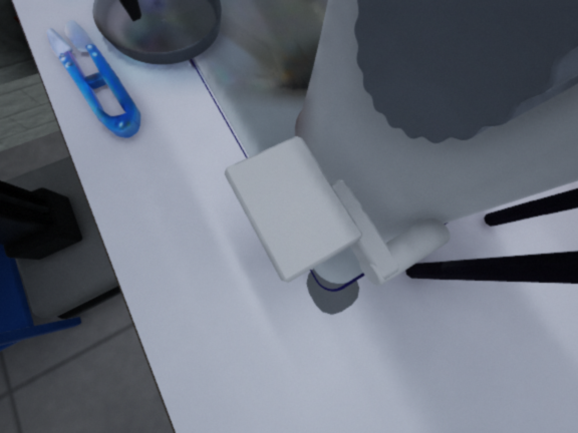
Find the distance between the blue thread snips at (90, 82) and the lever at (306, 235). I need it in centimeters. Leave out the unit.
20.4
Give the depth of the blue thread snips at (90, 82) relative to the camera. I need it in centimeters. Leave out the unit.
16.5
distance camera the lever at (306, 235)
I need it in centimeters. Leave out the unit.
7.8
